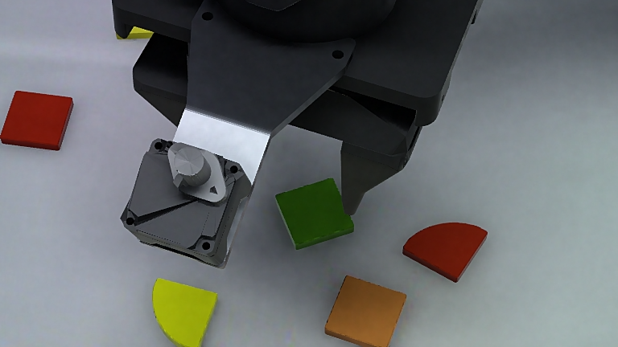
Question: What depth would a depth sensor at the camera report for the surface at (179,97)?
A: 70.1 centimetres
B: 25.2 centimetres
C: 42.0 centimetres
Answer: C

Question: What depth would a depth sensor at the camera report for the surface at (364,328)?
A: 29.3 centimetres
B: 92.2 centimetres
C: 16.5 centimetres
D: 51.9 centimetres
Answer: D

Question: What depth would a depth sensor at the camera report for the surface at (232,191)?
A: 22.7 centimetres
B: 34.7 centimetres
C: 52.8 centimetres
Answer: B

